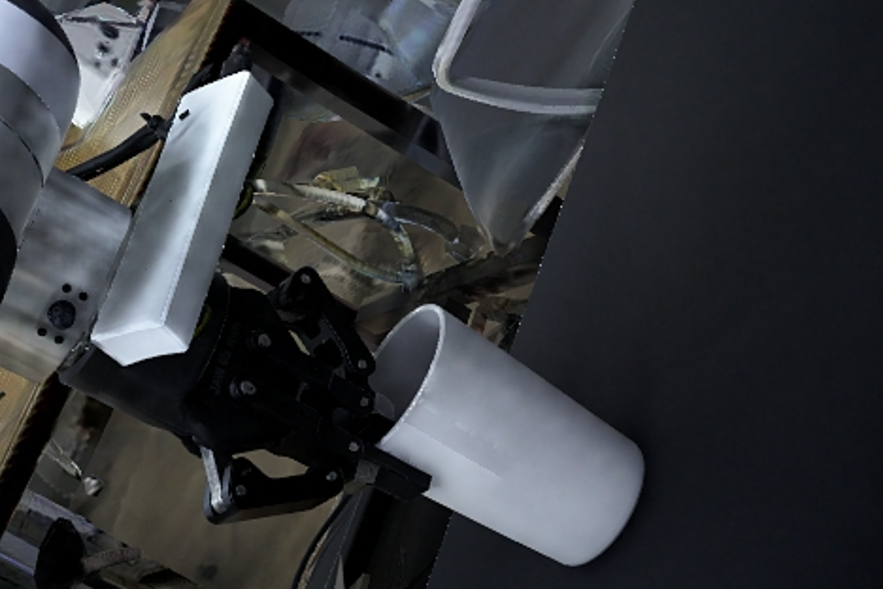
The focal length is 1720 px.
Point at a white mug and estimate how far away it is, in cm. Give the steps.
Location: (453, 418)
Edge pixels: (451, 509), (543, 378)
Size in the image = sqrt((543 - 451)^2 + (509 - 378)^2) = 160 px
Actual size: about 7.6 cm
Depth = focal length * actual size / size in the image = 1720 * 7.6 / 160 = 81.7 cm
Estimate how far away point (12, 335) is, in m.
0.712
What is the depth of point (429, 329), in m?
0.845
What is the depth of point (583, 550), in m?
0.820
